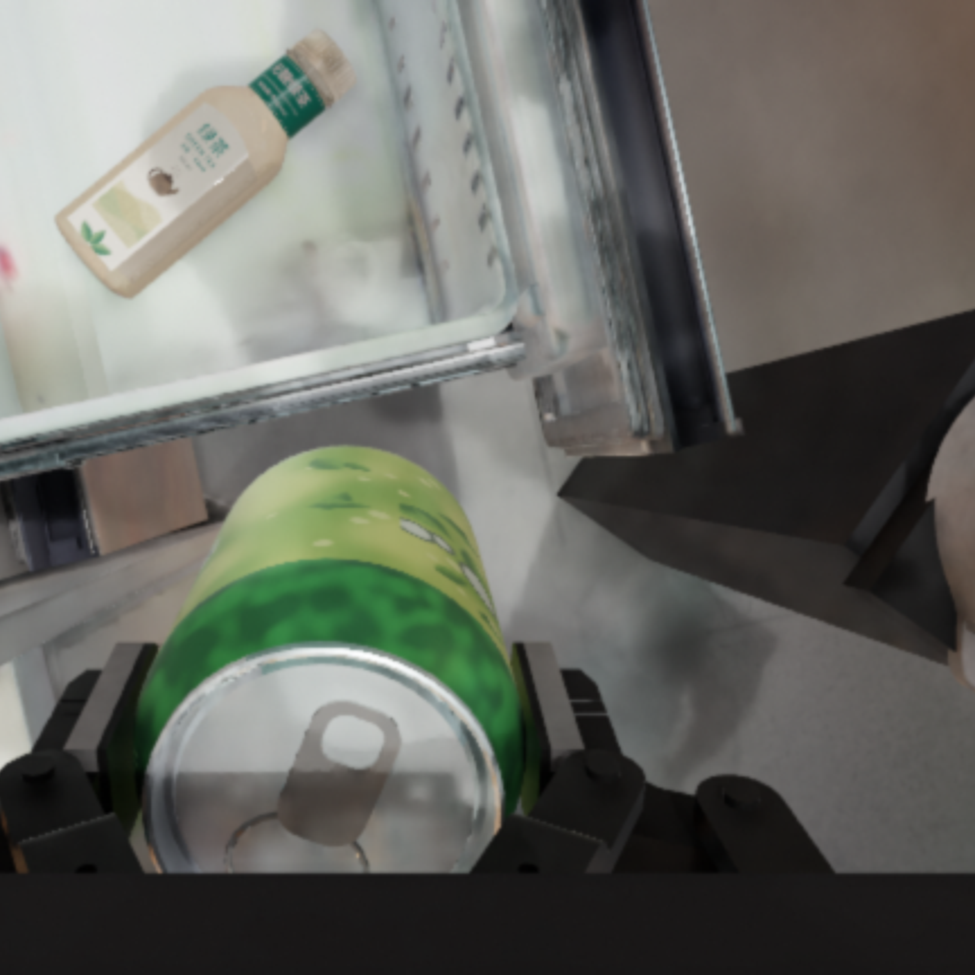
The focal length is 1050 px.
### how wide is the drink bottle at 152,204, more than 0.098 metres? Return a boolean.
false

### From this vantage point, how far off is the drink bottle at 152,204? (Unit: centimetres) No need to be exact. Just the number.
62

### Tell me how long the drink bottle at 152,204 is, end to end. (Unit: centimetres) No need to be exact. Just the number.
18

